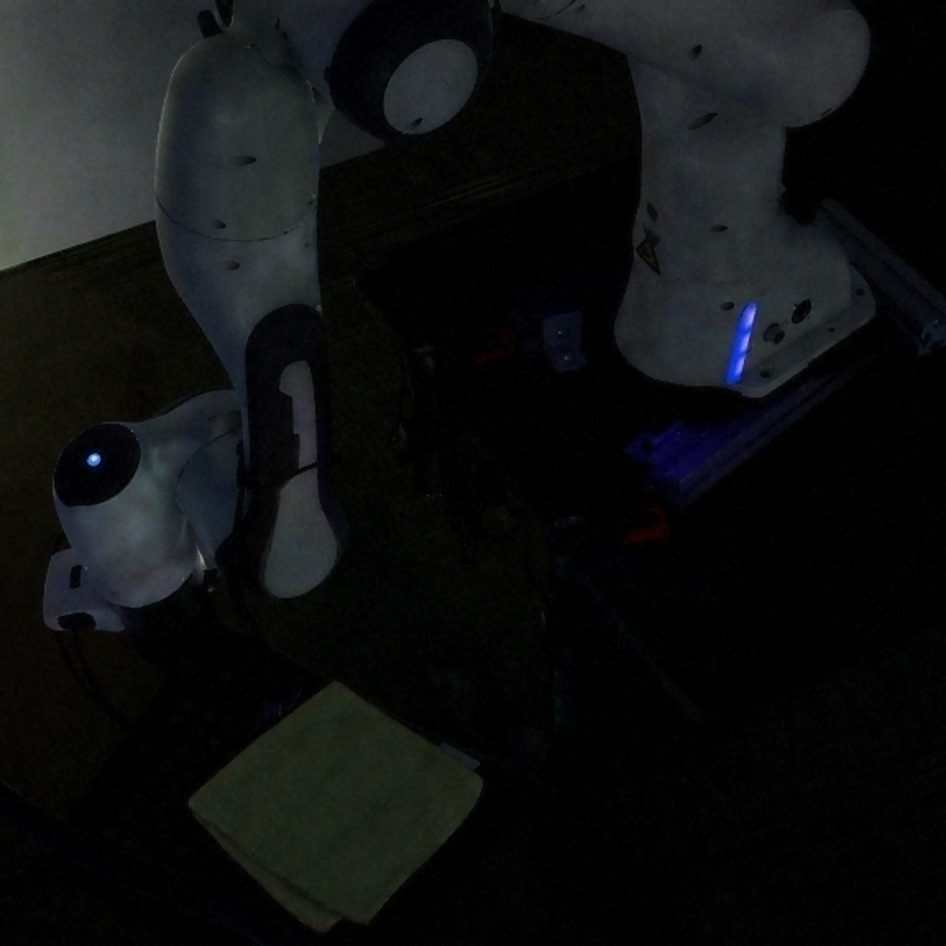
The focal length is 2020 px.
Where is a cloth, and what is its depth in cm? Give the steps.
Pixel: (291, 794)
Edge pixels: (258, 884), (405, 726)
Size in pixels = sqrt((405 - 258)^2 + (884 - 726)^2) = 216 px
Physical size ≈ 20.8 cm
Depth = focal length * physical size / size in pixels = 2020 * 20.8 / 216 = 194.5 cm
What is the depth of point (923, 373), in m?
1.761
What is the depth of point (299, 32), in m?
1.275
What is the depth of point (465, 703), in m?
2.362
